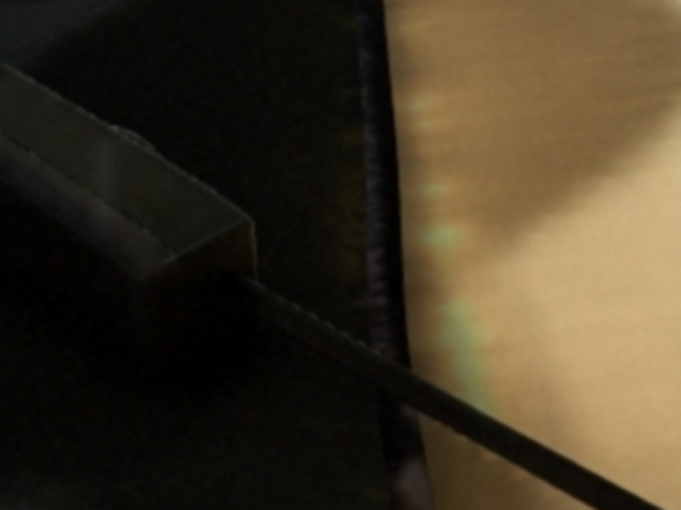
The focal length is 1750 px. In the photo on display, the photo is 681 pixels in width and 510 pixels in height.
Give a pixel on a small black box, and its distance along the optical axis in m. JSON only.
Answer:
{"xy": [110, 268], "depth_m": 0.192}

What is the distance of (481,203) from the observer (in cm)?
22.8

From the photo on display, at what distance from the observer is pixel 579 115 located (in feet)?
0.790

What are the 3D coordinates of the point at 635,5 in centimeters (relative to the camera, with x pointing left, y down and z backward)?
(-4.4, -3.7, -26.0)

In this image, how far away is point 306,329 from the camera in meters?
0.186

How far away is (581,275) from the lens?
0.711ft

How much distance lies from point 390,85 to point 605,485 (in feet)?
0.301

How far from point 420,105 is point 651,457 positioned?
0.071m

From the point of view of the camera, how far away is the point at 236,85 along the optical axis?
0.246m

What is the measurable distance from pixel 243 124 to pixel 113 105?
0.020 m

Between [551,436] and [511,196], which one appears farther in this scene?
[511,196]

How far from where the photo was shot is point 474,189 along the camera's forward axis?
0.231 m

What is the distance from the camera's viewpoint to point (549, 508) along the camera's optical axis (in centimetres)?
19.0

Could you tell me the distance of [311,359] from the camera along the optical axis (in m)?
0.197

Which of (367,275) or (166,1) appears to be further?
(166,1)

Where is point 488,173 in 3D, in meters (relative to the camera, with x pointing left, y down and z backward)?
(-0.020, -0.011, -0.233)

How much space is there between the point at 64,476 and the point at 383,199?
6.1 cm

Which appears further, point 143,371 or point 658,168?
point 658,168
